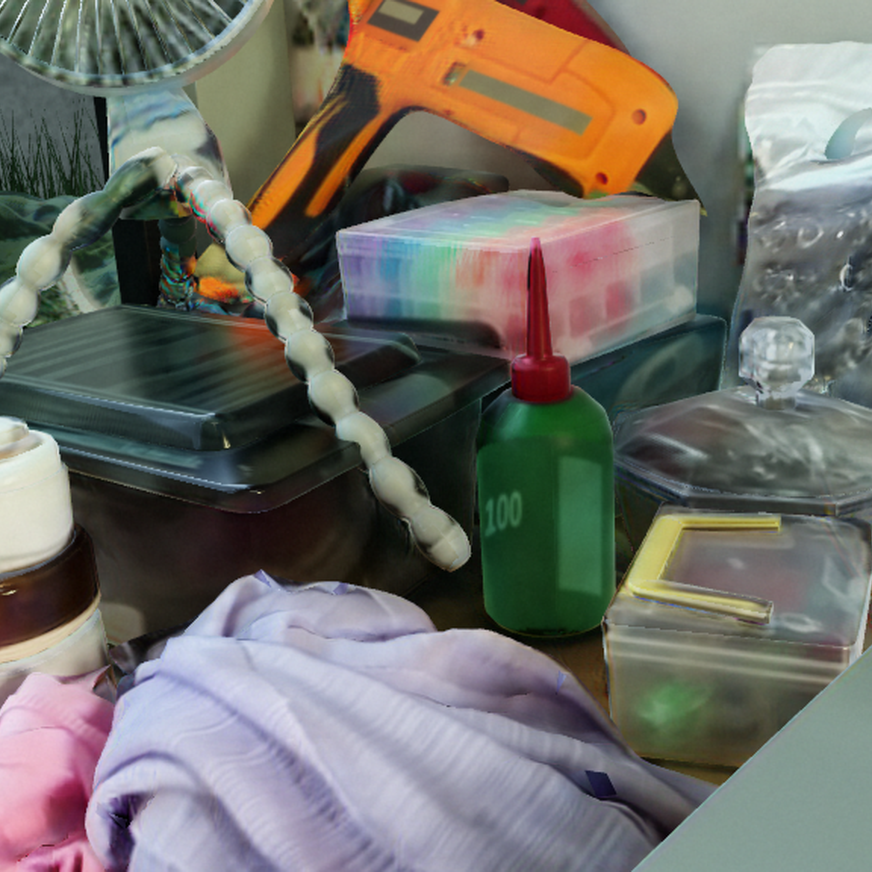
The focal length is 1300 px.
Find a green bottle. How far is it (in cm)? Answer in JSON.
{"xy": [556, 559], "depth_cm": 43.8}
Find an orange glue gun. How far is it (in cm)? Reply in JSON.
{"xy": [515, 97], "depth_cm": 53.6}
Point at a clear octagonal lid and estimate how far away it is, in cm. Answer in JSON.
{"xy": [840, 473], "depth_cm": 42.8}
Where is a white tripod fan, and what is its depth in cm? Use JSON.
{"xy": [97, 52], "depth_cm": 43.3}
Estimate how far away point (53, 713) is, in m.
0.332
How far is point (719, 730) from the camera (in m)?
0.365
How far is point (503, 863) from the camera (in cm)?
25.8
